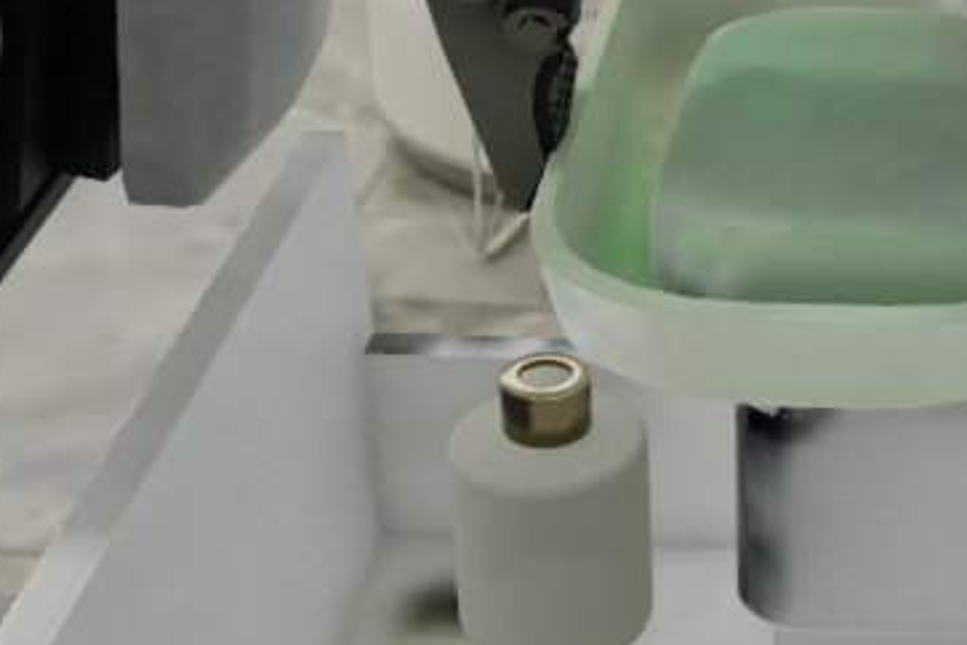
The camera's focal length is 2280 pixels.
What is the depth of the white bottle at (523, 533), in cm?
75.2
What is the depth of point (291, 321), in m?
0.72
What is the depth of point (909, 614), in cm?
38.0
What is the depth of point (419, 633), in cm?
77.2
